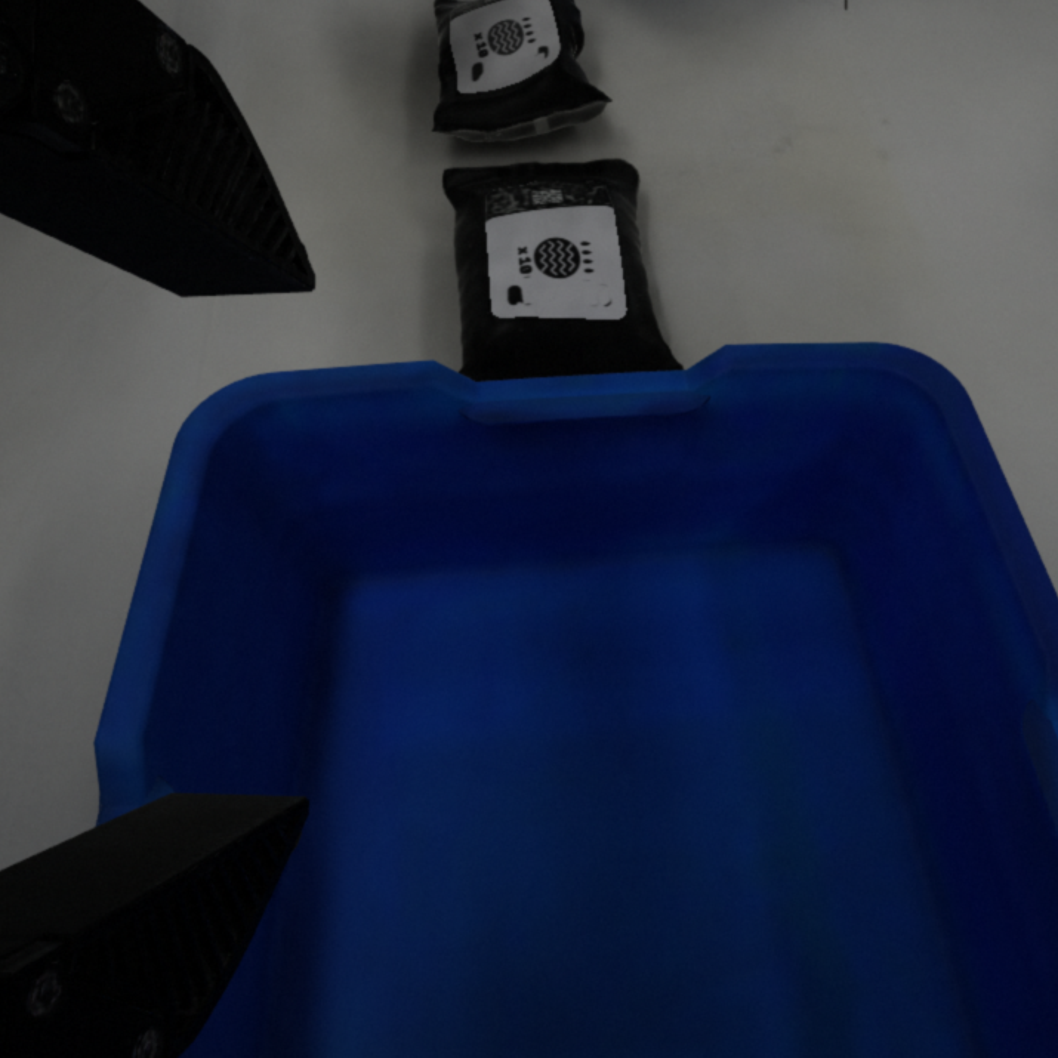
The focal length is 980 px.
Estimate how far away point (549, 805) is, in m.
0.298
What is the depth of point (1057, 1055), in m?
0.235
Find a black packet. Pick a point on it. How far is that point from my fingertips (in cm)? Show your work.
Where the fingertips would meet: at (292, 541), depth ≈ 19.4 cm
Black packet: at (543, 91), depth ≈ 47.4 cm
Forward = object depth − fingertip depth = 47.4 − 19.4 = 28.0 cm
Right of the fingertips ≈ 2.5 cm
Down from the fingertips ≈ -20.4 cm
Straight-line distance = √(forward² + right² + down²) = √(28.0² + 2.5² + (-20.4)²) = 34.7 cm
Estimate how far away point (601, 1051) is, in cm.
26.0
